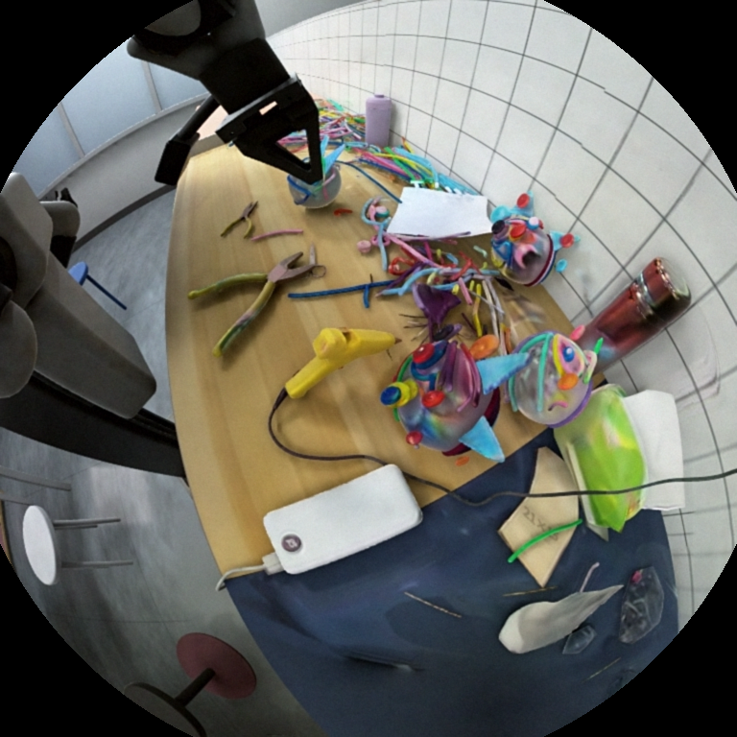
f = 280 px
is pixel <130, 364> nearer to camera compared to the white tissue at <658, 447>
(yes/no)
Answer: No
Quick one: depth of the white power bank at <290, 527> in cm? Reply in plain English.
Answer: Estimated at 23.7 cm.
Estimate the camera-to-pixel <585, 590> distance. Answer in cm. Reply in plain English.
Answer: Its depth is about 21.3 cm.
